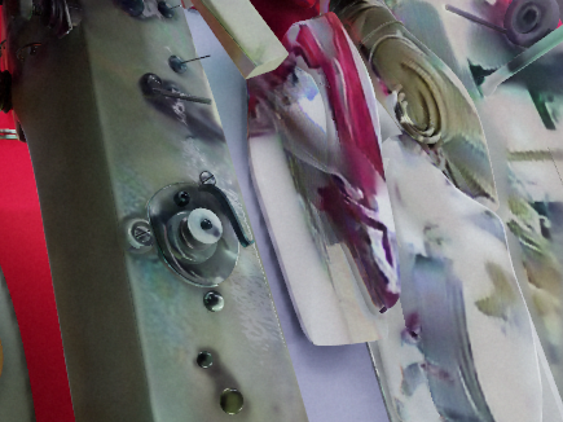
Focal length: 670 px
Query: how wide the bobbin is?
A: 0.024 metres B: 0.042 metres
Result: A
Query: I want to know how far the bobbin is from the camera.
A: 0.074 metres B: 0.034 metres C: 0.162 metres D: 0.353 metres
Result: D
